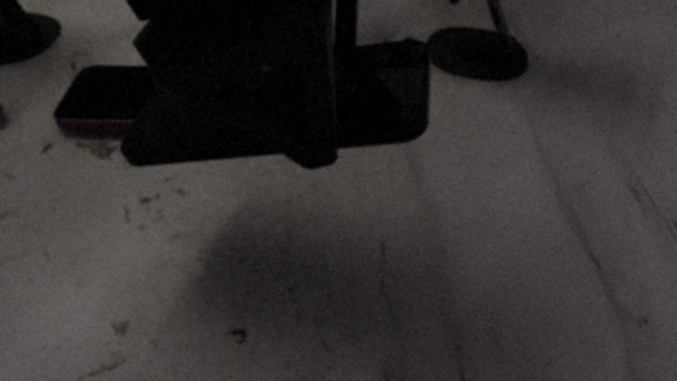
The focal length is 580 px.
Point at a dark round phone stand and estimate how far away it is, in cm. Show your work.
Location: (503, 61)
Edge pixels: (442, 71), (510, 34)
Size in the image = √((510 - 442)² + (71 - 34)²) = 77 px
Real size ≈ 6.2 cm
Depth = focal length · real size / size in the image = 580 · 6.2 / 77 = 46.7 cm
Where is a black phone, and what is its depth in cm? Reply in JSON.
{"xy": [364, 115], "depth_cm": 25.1}
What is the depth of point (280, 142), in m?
0.242
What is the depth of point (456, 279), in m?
0.310
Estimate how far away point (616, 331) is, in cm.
29.0
